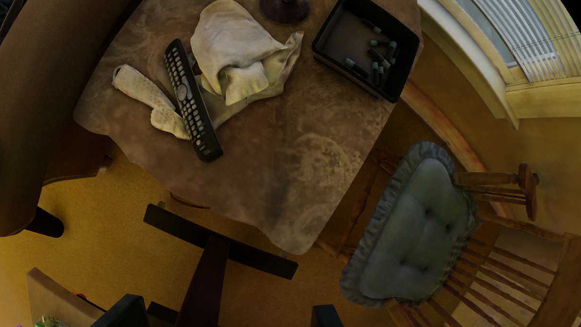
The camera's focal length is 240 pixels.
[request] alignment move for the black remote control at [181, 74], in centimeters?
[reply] Left 12.2 cm and up 20.5 cm.
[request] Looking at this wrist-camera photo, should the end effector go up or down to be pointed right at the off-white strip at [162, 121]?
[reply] Up.
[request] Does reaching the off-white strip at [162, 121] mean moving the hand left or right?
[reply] Left.
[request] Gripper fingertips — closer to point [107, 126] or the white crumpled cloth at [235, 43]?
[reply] The white crumpled cloth at [235, 43].
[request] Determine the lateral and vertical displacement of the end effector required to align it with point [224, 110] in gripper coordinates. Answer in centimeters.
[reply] Left 6.0 cm and up 15.2 cm.
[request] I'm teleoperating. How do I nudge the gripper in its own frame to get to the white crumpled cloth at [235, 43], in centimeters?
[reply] Left 3.6 cm, up 23.6 cm and forward 23.4 cm.
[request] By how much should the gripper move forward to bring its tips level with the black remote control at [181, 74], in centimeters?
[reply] 26.1 cm.
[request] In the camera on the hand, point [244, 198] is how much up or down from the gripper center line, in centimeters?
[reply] Up 0.8 cm.
